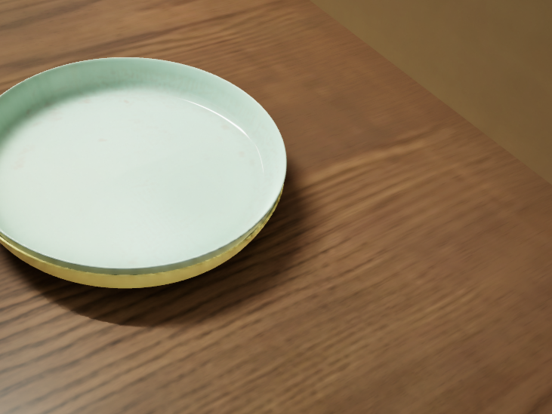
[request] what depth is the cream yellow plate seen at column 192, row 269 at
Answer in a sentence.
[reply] The cream yellow plate seen at column 192, row 269 is at a depth of 40.7 cm.
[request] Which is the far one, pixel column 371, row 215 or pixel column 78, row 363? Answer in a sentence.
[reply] Checking pixel column 371, row 215 against pixel column 78, row 363, the farther from the camera turns out to be pixel column 371, row 215.
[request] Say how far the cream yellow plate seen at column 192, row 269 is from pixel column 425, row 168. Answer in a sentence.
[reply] distance from the cream yellow plate seen at column 192, row 269 to pixel column 425, row 168 is roughly 19.5 cm
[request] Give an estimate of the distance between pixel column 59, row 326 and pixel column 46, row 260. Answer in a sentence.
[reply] Going straight from pixel column 59, row 326 to pixel column 46, row 260 covers 3.4 cm.
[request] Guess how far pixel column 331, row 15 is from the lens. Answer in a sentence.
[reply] Pixel column 331, row 15 lies at roughly 65.6 cm from the camera.
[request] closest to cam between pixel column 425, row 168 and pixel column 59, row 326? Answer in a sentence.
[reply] In the comparison between pixel column 425, row 168 and pixel column 59, row 326, the closer to the camera is pixel column 59, row 326.
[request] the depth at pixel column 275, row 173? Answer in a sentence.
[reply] The estimated depth of pixel column 275, row 173 from the camera is 47.1 cm.
